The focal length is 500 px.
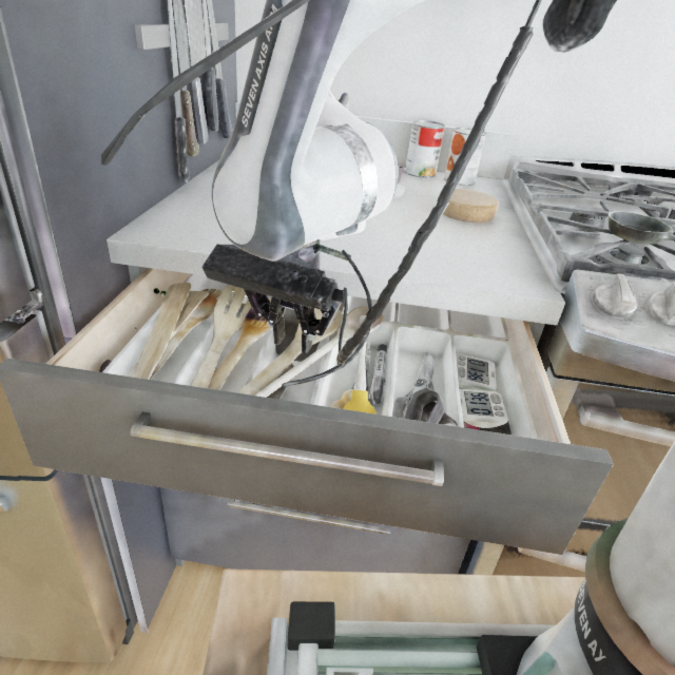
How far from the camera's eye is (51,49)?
57.9cm

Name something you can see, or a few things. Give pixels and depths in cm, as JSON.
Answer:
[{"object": "kitchen shears", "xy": [413, 409], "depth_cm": 66.0}, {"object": "slotted wooden turner", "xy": [220, 336], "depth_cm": 76.6}, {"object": "red label can", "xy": [423, 153], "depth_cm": 114.9}, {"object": "open utensil drawer", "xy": [546, 517], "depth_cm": 56.4}]

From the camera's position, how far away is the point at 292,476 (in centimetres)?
58.6

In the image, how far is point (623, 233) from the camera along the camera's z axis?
0.795 metres

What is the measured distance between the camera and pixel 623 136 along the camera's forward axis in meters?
1.159

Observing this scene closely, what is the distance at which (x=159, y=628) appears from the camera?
1.148m

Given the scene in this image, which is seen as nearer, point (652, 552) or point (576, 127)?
point (652, 552)

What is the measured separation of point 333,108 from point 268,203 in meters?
0.139

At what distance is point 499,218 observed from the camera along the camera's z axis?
3.210 feet

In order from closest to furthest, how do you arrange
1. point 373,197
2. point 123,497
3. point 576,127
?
point 373,197, point 123,497, point 576,127

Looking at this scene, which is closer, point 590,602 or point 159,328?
point 590,602

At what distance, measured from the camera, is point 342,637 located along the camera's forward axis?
429 mm

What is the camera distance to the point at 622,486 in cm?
82.2

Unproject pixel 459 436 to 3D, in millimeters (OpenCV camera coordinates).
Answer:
(127, 103, 523)

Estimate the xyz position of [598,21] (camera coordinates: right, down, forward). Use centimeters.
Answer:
(41.0, -49.6, 78.6)

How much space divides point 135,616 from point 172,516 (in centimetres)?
24.8

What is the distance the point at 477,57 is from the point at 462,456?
0.967 meters

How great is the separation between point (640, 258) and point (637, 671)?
0.726 metres
